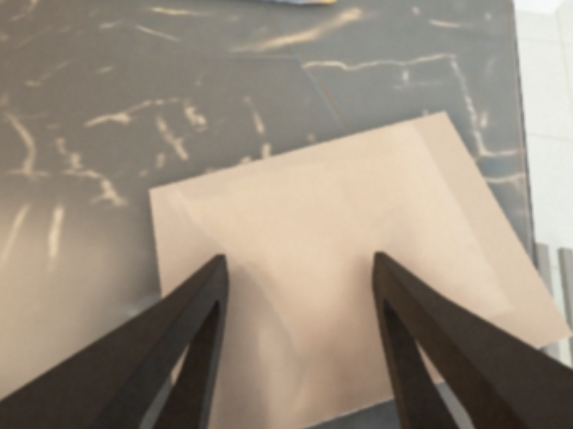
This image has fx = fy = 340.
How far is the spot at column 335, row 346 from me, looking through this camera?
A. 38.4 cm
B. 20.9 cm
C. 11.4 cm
C.
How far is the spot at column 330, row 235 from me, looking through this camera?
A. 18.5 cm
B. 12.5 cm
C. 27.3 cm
B.
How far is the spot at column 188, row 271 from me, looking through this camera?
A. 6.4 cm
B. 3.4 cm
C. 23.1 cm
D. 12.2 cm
D.
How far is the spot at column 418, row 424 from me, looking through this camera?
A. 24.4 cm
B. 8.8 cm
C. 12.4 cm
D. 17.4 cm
B.
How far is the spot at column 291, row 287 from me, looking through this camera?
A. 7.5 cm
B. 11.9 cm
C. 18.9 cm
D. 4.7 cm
B.
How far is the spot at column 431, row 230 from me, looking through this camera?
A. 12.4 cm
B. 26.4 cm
A.
